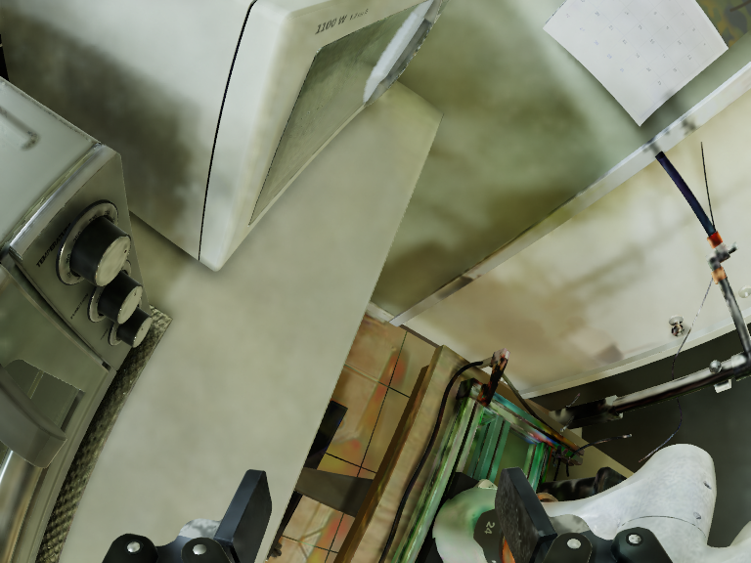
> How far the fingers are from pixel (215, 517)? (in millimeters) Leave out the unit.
263
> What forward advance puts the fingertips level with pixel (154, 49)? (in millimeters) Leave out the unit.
70
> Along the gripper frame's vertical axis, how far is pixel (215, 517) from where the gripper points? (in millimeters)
173 down
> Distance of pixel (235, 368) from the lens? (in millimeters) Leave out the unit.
346
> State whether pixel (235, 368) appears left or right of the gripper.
left
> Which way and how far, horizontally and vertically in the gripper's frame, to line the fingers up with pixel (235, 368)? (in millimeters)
150 to the left, then 48 down
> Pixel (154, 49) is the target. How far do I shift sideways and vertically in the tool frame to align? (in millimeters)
144 to the left, then 215 up
